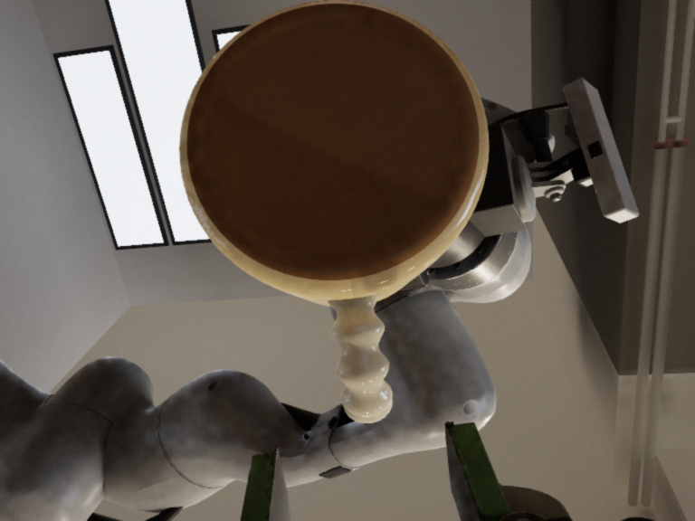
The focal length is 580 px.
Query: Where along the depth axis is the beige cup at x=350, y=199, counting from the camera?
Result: The beige cup at x=350, y=199 lies at roughly 0.164 meters from the camera.
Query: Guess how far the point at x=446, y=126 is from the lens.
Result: The point at x=446, y=126 appears at a camera distance of 0.167 meters.
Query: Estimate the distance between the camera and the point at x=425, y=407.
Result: The distance from the camera to the point at x=425, y=407 is 0.431 meters.
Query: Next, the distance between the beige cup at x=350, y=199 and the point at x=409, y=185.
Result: Measured point to point, the beige cup at x=350, y=199 and the point at x=409, y=185 are 0.017 meters apart.
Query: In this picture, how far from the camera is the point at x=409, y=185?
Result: The distance from the camera to the point at x=409, y=185 is 0.164 meters.
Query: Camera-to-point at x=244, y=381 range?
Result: The camera's distance to the point at x=244, y=381 comes out to 0.589 meters.
